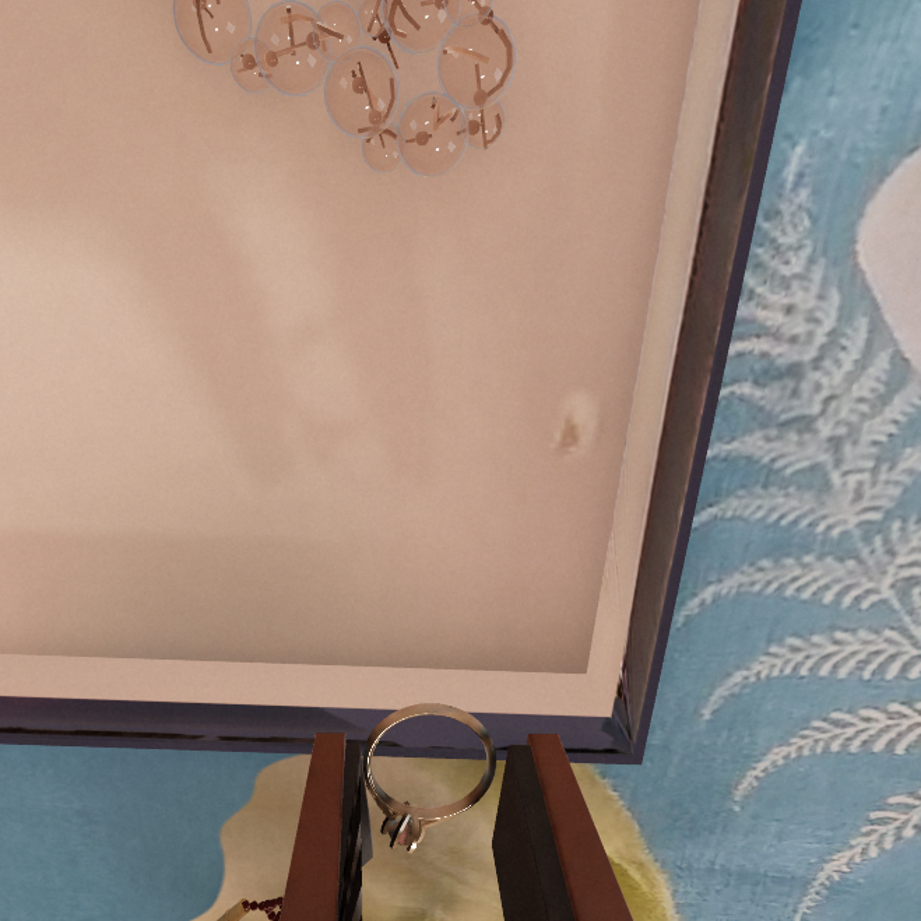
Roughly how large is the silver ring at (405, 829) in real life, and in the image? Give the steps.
Physical size ≈ 2.1 cm
Edge pixels: (375, 802), (480, 723)
Size in pixels = sqrt((480 - 375)^2 + (802 - 723)^2) = 131 px
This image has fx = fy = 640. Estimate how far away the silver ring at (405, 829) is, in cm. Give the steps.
Distance from the camera = focal length * physical size / size in pixels = 640 * 2.1 / 131 = 10.3 cm
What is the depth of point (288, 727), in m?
0.125
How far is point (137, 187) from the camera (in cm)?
11.6
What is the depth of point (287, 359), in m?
0.126
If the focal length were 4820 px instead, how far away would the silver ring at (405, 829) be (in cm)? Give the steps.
Distance from the camera = focal length * physical size / size in pixels = 4820 * 2.1 / 131 = 77.3 cm
